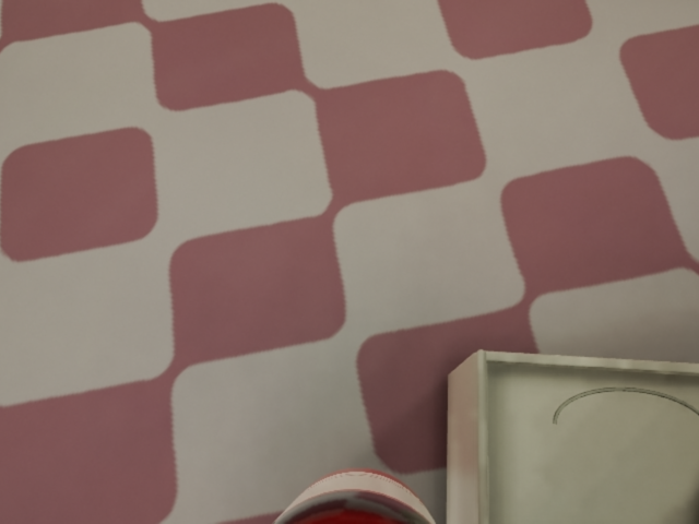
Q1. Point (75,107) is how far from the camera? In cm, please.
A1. I'd say 31.0 cm.

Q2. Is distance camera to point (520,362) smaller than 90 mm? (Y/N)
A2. N

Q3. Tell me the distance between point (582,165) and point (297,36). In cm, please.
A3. approx 18.0 cm

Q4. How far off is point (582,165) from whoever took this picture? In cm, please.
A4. Somewhere near 28.5 cm.

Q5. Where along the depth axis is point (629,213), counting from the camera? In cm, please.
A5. Roughly 27.5 cm from the viewpoint.

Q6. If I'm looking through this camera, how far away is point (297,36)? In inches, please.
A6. About 12.6 in from the camera.

